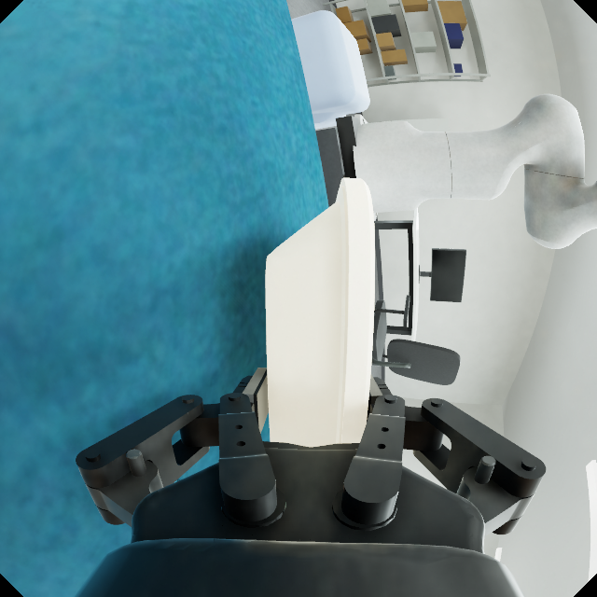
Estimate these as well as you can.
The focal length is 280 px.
Comparing how far the surface at (447, 469) and the cream food container near (301, 287) are from the camera, the farther is the cream food container near (301, 287).
The surface at (136, 284) sits 11.2 cm from the camera.
From the cream food container near (301, 287) to the surface at (136, 284) it is 7.5 cm.
